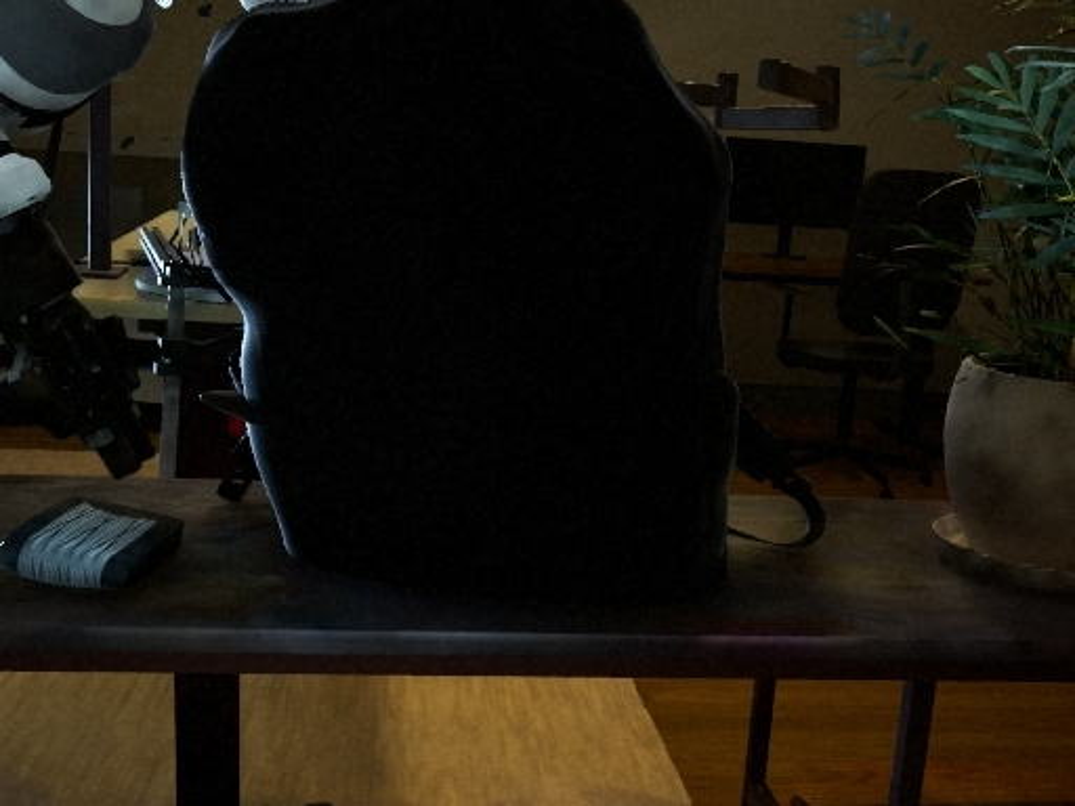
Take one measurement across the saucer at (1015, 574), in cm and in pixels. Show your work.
True size ≈ 11.7 cm
Edges: (932, 528), (1066, 593)
Size in pixels = sqrt((1066 - 932)^2 + (593 - 528)^2) = 149 px
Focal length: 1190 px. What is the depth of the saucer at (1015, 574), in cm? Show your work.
Depth = focal length * true size / size in pixels = 1190 * 11.7 / 149 = 93.4 cm
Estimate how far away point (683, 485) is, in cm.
78.9
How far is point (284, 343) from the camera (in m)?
0.812
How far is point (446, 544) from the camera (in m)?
0.798
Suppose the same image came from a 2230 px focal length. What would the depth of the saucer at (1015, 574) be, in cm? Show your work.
Depth = focal length * true size / size in pixels = 2230 * 11.7 / 149 = 175.1 cm
